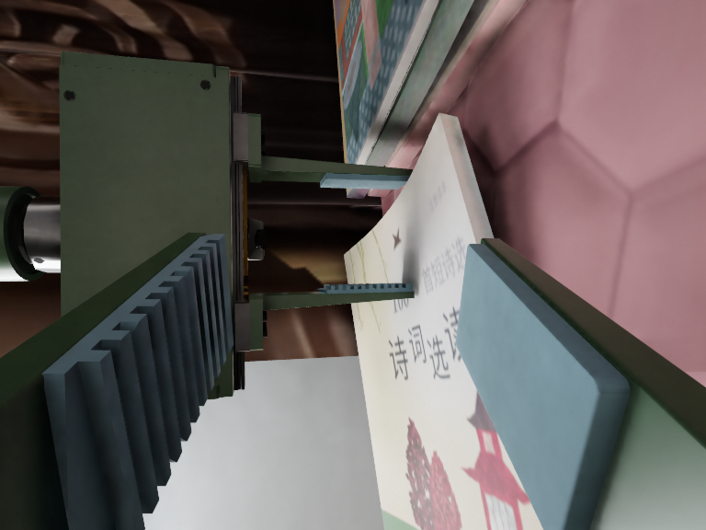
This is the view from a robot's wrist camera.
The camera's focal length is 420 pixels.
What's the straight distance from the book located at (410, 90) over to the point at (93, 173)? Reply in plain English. Straight-line distance, the book located at (410, 90) to the point at (93, 173): 0.147m.
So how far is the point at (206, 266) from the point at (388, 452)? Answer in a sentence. The direct distance between the point at (206, 266) and the point at (388, 452) works out to 0.249m.
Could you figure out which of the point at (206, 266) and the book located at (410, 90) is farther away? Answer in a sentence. In terms of distance to the camera, between the point at (206, 266) and the book located at (410, 90) the larger belongs to the book located at (410, 90).
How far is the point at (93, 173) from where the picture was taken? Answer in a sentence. The z-distance from the camera to the point at (93, 173) is 0.184m.
